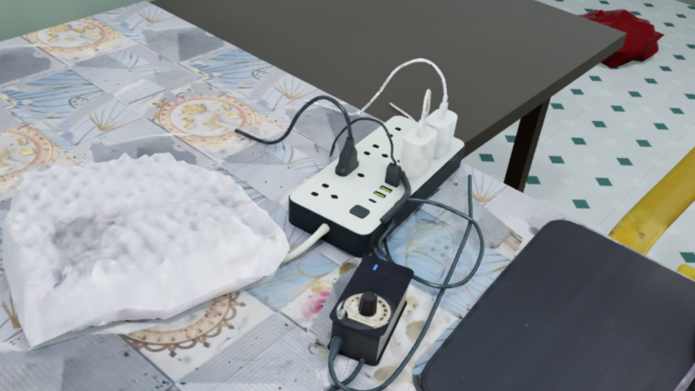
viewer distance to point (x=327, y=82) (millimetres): 1007
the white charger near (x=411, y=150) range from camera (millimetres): 755
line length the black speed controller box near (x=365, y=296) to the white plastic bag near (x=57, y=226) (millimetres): 267
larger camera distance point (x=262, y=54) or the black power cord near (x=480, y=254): point (x=262, y=54)
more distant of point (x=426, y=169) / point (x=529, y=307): point (x=426, y=169)
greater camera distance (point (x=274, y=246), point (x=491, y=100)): point (x=491, y=100)
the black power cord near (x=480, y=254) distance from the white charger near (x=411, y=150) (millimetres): 135
